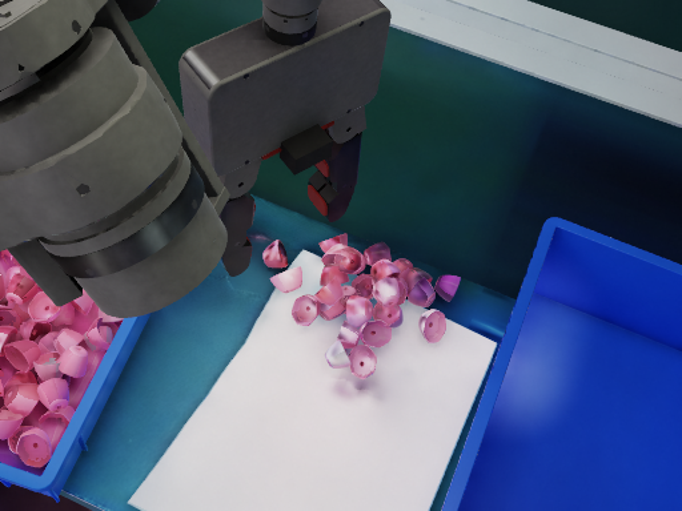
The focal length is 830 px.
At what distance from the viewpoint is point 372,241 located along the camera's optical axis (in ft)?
3.403

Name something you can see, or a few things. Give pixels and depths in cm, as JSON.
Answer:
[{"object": "blue crate", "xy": [64, 457], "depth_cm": 76.1}]

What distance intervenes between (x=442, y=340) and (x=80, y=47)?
0.669m

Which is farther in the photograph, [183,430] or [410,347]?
[410,347]

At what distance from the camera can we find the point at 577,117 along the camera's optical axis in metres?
1.176

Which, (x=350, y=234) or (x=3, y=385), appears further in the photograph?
(x=350, y=234)

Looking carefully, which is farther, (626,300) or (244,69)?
(626,300)

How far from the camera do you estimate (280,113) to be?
2.277 ft

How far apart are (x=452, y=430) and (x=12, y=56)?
0.675 meters

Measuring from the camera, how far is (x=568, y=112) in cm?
118.0

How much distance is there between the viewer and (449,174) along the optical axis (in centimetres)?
110.3

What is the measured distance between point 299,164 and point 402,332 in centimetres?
29.1

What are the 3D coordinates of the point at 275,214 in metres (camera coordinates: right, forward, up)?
(-0.081, 1.016, 0.050)

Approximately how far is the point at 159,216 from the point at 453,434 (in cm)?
59.3

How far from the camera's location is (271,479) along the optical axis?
84.0cm

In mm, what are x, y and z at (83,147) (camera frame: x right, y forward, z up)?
(-102, 330, 43)

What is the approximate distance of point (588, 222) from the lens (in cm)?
108.1

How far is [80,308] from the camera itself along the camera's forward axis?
888 mm
